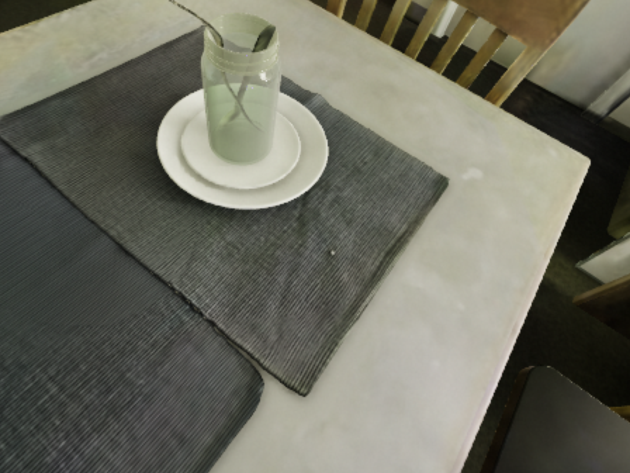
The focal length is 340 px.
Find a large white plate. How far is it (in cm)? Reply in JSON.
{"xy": [190, 183], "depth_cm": 36.3}
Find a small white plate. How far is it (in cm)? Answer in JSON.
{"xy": [224, 176], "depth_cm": 37.7}
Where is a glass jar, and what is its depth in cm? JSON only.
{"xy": [249, 134], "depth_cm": 34.8}
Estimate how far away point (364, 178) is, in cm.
42.4
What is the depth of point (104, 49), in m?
0.48
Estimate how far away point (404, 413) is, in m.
0.30
